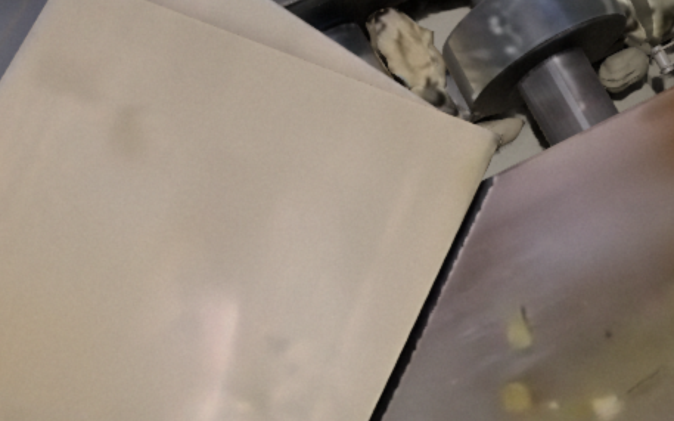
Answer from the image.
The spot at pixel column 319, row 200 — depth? 0.453 meters
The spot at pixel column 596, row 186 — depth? 0.483 meters
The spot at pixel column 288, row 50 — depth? 0.484 meters
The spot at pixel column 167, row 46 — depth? 0.470 meters
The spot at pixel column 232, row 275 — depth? 0.445 meters
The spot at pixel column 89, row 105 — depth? 0.463 meters
